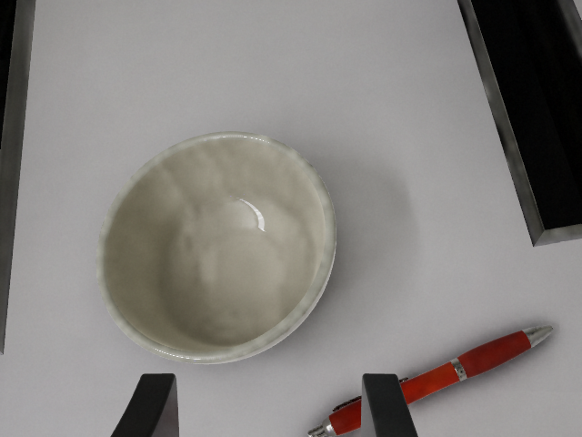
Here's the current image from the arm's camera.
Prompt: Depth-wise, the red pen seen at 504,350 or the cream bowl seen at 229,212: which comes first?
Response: Closer: the red pen

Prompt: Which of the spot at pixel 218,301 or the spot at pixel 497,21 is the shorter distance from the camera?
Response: The spot at pixel 218,301 is closer.

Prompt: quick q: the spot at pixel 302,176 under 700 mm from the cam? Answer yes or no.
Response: Yes

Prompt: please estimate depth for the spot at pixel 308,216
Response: Maybe 355 mm.

